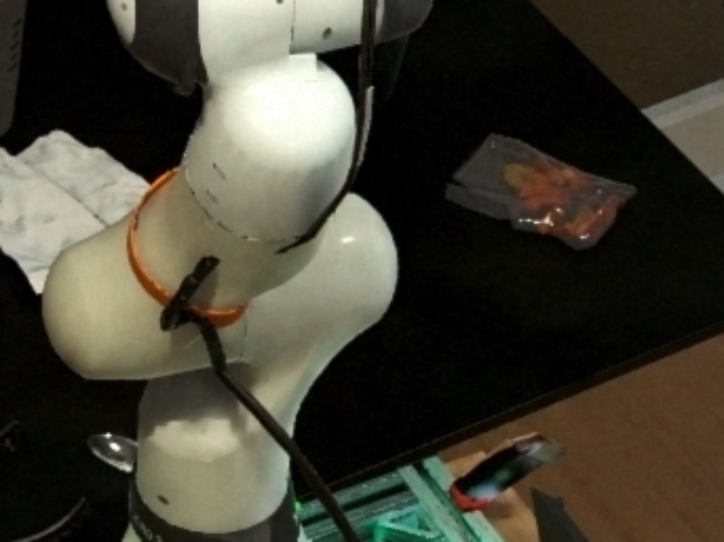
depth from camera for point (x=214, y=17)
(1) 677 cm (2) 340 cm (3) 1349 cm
(2)
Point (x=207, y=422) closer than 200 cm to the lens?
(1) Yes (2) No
(2)
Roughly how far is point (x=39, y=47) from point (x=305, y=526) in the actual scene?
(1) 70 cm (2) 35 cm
(1)
